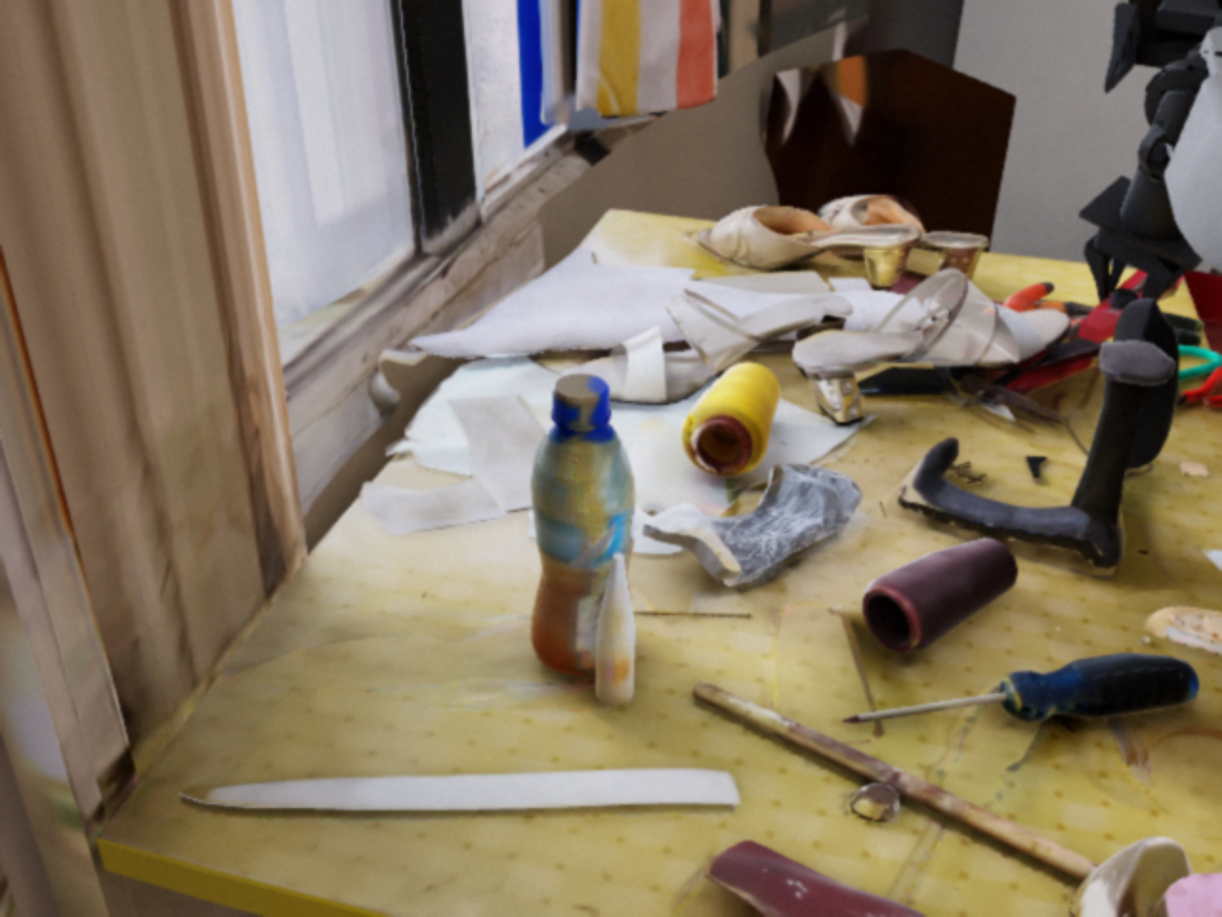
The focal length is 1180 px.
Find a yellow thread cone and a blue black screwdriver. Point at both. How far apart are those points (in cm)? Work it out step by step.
Yellow thread cone: at (745, 398), depth ≈ 93.4 cm
Blue black screwdriver: at (1112, 684), depth ≈ 70.4 cm
Difference in the image plane ≈ 26.5 cm
Depth difference = 93.4 − 70.4 = 23.0 cm
Straight-line distance = √(difference in the image plane² + depth difference²) = √(26.5² + 23.0²) = 35.1 cm
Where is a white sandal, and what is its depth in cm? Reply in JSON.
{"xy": [1033, 337], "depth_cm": 104.0}
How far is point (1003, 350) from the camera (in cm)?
104.8
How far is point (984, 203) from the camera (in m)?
2.240
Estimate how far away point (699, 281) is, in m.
1.283
